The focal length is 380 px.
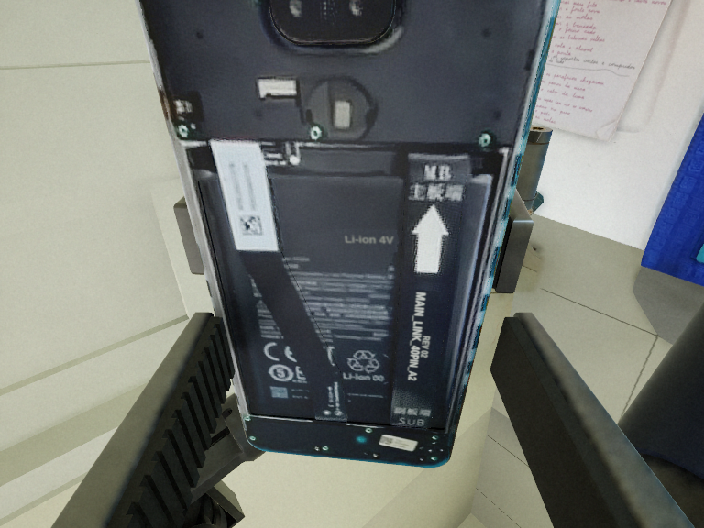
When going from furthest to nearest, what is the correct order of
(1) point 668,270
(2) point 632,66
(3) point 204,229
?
1. (1) point 668,270
2. (2) point 632,66
3. (3) point 204,229

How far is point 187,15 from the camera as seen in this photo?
0.067m

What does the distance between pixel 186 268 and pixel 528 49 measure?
2.467 feet

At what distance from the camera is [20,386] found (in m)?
0.630

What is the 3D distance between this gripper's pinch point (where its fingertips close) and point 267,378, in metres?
0.036

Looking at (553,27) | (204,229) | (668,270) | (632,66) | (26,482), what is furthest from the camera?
(26,482)

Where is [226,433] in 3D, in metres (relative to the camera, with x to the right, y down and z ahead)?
(-0.155, 0.209, 0.464)

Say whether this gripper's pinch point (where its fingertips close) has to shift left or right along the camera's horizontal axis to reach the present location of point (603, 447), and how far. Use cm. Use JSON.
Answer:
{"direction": "right", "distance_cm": 4.1}

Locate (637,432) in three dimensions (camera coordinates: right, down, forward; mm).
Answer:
(373, 220, 491)

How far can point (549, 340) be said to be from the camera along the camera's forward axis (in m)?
0.087

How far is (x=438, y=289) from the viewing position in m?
0.093

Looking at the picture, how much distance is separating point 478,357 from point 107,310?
1239mm

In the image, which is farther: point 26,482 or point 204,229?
point 26,482

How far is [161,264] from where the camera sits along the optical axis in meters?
0.713

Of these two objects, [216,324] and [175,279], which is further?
[175,279]

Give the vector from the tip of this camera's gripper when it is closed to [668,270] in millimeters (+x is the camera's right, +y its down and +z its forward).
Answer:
(314, -9, 265)

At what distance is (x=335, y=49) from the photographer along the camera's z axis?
0.220 ft

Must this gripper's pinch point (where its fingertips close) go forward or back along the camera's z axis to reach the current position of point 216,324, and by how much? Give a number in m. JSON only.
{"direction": "back", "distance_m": 0.018}

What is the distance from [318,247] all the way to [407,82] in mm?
40

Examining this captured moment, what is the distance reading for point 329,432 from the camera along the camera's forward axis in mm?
128

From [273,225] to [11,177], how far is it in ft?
2.079

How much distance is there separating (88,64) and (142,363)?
53.0cm

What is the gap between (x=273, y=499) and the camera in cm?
94.9

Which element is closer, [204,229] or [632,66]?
[204,229]

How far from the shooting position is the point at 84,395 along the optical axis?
2.302ft

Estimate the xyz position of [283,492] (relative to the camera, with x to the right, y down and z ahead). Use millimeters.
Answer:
(-176, 589, 967)

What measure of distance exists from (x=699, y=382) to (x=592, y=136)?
41.8 cm
